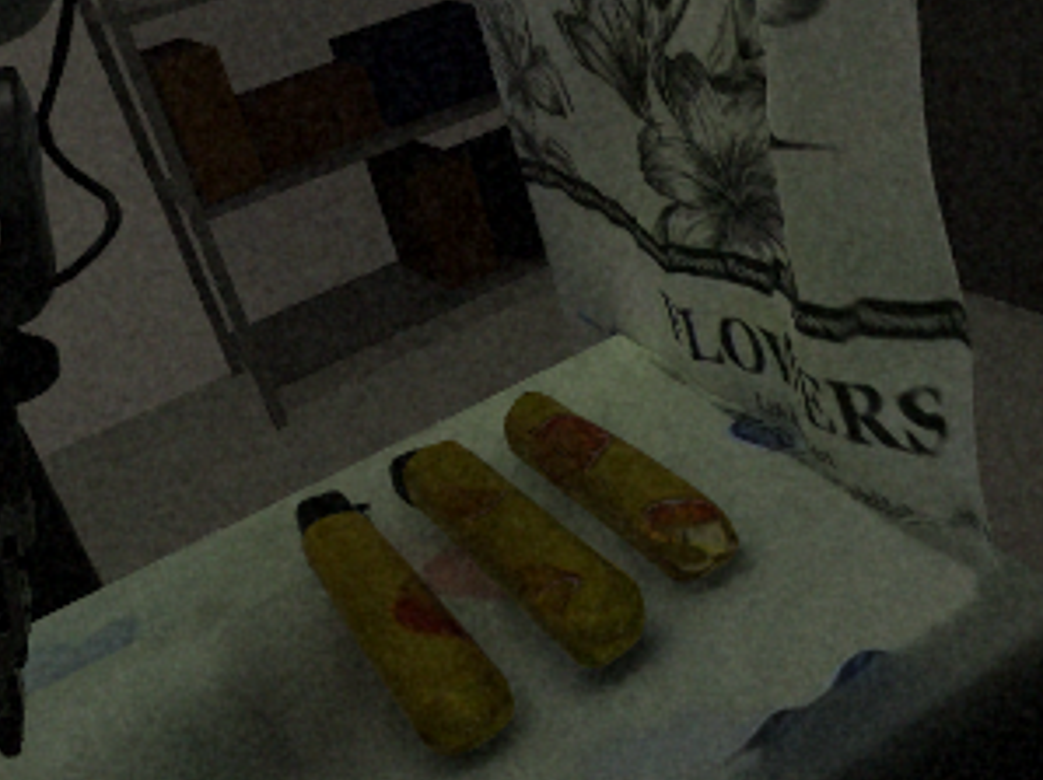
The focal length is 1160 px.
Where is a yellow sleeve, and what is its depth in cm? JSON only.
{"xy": [460, 711], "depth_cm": 55.9}
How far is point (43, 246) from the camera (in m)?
0.475
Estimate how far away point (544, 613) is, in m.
0.605
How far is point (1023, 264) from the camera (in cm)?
217.8
